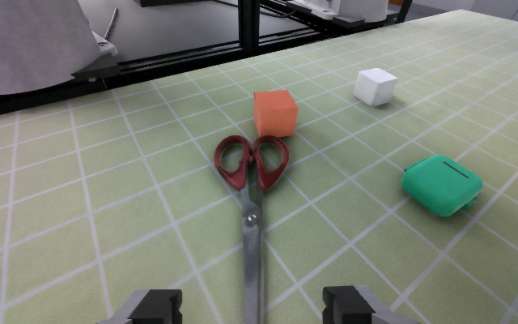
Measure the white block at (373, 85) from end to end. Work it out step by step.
Actual span: about 4.6 cm
Edge pixels: (367, 104), (380, 68)
Span in the image = sqrt((380 - 367)^2 + (104 - 68)^2) = 38 px
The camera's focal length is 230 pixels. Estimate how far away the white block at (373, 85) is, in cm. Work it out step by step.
Distance = focal length * actual span / span in the image = 230 * 4.6 / 38 = 27.8 cm
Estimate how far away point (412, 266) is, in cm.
14.8
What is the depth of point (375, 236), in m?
0.162
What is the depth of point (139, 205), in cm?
17.3
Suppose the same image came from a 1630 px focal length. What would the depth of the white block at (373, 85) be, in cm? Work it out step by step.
Distance = focal length * actual span / span in the image = 1630 * 4.6 / 38 = 197.3 cm
